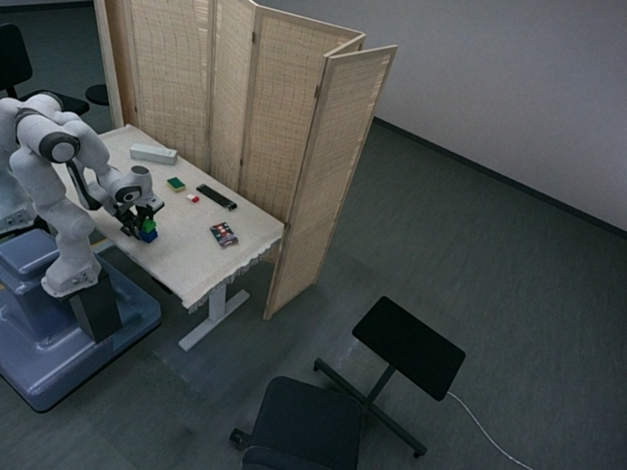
spatial distance the long grey box located at (x=150, y=155) to the long black flat bar located at (x=214, y=195):
0.50 metres
straight-line distance the surface at (x=16, y=191) to the dark patterned packet located at (x=220, y=232):
0.91 metres
camera-to-dark patterned packet located at (x=220, y=232) distance:
1.96 metres
estimated depth of the long grey box located at (x=150, y=155):
2.28 metres
distance from camera to the surface at (x=286, y=431):
1.57 metres
real distance the black stand located at (x=432, y=371) to the surface at (x=206, y=126):
2.07 metres
camera-to-long black flat bar located at (x=214, y=195) distance:
2.17 metres
depth reading for the black stand located at (x=432, y=371):
1.60 metres
